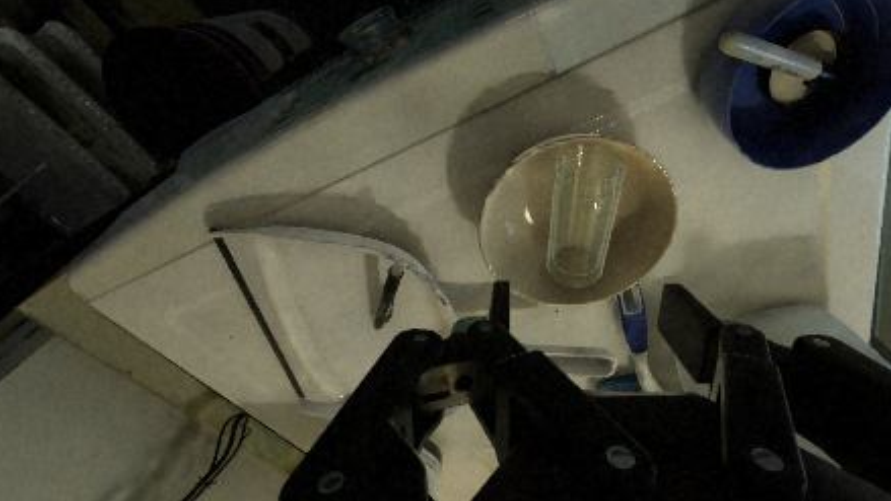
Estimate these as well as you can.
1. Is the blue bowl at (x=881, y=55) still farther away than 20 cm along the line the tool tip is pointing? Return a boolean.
false
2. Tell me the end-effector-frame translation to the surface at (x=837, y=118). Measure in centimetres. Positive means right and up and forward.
[+19.1, +7.2, +12.9]
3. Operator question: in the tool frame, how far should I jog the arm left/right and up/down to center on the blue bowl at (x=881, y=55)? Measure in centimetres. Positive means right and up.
[+19.8, +10.9]
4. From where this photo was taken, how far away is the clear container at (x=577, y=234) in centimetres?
27.3
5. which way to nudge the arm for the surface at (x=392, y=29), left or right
left
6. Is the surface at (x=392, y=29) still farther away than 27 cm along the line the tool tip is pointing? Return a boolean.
false
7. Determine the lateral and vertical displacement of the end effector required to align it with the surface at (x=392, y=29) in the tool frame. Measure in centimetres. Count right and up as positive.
[-12.1, +13.8]
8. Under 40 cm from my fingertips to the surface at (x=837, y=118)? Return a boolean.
true
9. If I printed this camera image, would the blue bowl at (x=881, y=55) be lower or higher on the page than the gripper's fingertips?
higher
